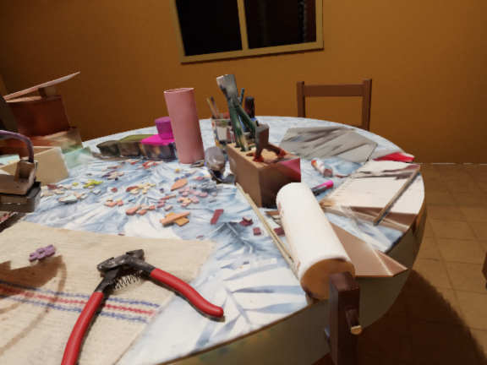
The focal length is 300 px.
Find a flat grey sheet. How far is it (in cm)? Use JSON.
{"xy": [358, 149], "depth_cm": 77.3}
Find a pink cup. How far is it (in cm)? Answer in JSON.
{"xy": [185, 133], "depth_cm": 77.3}
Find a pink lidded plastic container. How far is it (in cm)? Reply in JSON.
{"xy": [156, 149], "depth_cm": 86.0}
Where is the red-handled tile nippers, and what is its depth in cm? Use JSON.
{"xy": [70, 353], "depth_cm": 29.2}
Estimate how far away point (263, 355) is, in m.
0.324
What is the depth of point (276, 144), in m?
0.902
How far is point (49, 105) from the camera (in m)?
0.841
